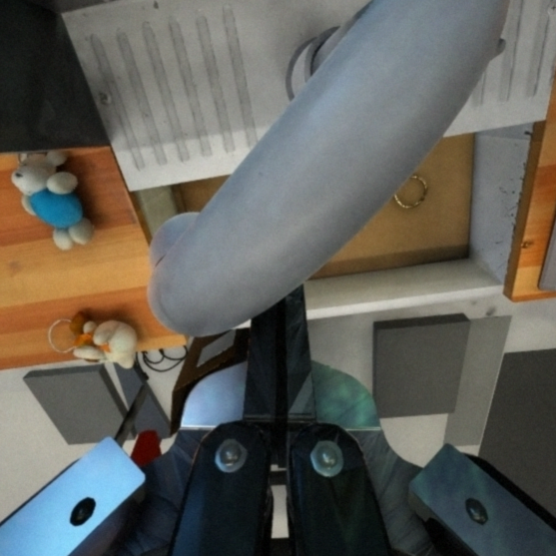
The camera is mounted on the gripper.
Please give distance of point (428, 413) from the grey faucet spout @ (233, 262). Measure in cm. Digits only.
133.9

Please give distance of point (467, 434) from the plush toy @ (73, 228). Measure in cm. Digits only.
154.8

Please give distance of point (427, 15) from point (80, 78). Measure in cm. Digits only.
25.9

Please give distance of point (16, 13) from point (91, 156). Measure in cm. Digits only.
8.9

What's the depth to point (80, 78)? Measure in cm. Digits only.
21.2

